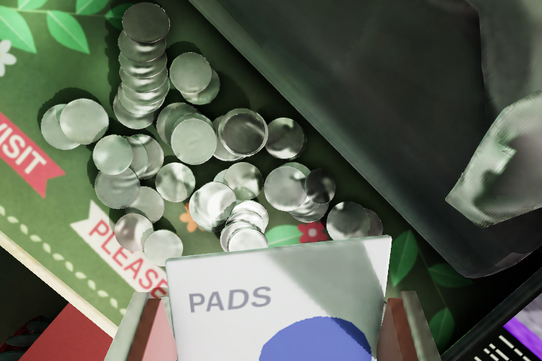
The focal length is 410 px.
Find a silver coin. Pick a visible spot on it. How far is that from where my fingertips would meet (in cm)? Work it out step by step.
Where the fingertips would meet: pixel (275, 326), depth ≈ 10.2 cm
Silver coin: pixel (288, 195), depth ≈ 22.5 cm
Ahead = object depth − fingertip depth = 22.5 − 10.2 = 12.3 cm
Right of the fingertips ≈ 0.3 cm
Down from the fingertips ≈ -3.8 cm
Straight-line distance = √(ahead² + right² + down²) = √(12.3² + 0.3² + (-3.8)²) = 12.9 cm
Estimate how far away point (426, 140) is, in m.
0.207
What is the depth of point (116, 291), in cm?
23.0
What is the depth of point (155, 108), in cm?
22.2
